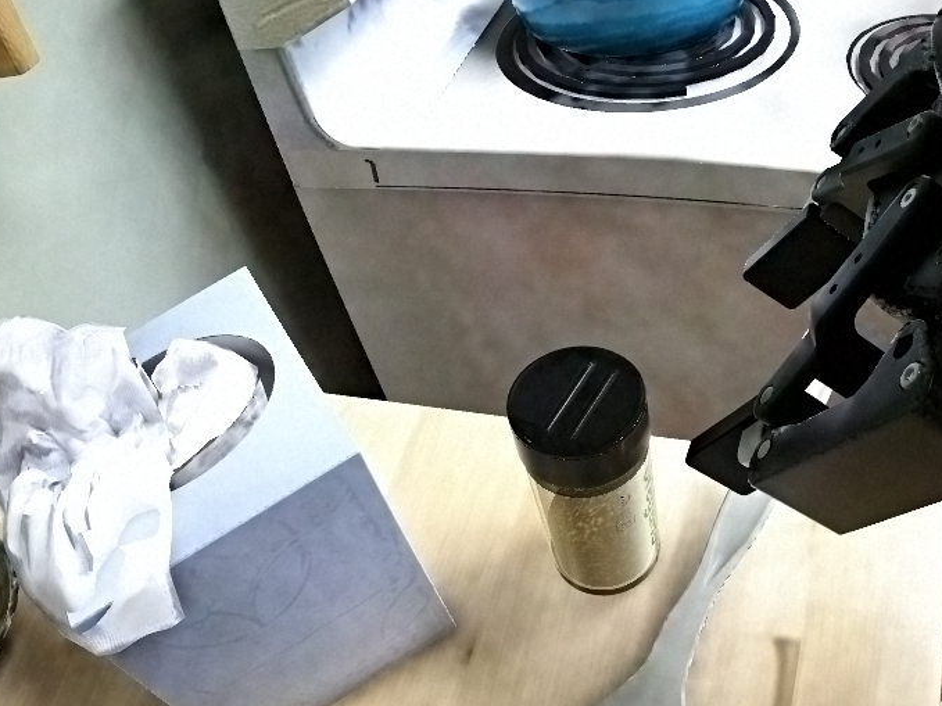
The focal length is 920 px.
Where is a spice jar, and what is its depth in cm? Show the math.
Pixel: (587, 534)
Edge pixels: (546, 536), (657, 514)
Size in the image = √((657 − 546)² + (536 − 514)²) = 113 px
Actual size ≈ 4.5 cm
Distance from the camera = focal length × actual size ÷ size in the image = 920 × 4.5 ÷ 113 = 36.6 cm
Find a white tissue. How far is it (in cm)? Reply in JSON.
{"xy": [96, 382], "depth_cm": 28.1}
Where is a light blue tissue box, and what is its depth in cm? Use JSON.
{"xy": [217, 366], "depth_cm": 29.8}
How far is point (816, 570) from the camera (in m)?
0.381
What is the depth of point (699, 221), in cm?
59.5
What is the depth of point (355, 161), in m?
0.618
